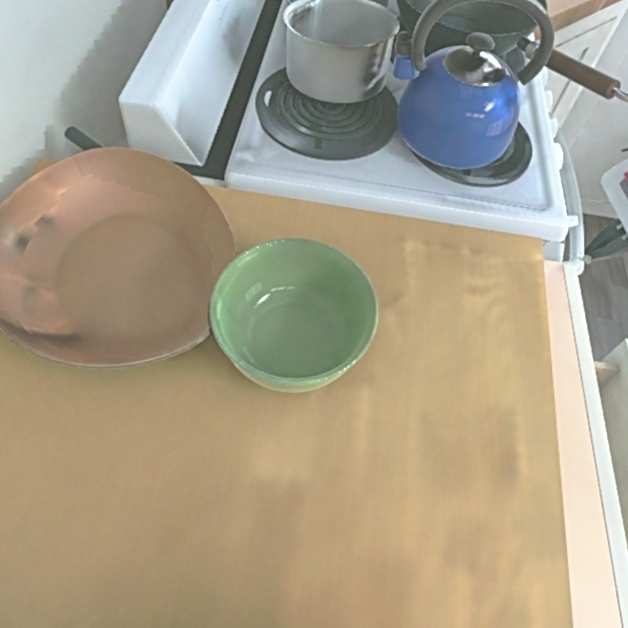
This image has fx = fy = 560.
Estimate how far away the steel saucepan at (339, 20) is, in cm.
77.9
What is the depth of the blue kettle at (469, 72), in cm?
70.4
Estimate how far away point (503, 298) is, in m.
0.665
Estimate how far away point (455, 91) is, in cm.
67.5
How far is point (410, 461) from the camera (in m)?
0.537
